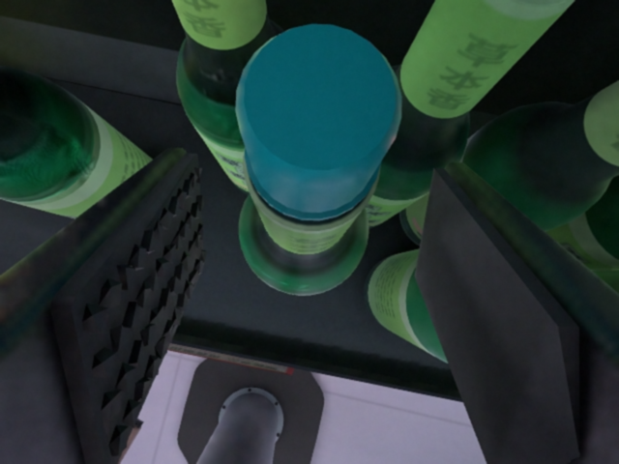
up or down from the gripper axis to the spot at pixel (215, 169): down
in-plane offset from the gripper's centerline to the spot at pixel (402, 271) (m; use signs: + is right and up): +0.038, -0.061
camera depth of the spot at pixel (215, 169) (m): 0.291
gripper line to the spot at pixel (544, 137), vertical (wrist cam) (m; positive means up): +0.003
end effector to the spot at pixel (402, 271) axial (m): 0.081
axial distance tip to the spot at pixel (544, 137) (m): 0.055
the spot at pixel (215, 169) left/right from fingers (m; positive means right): -0.064
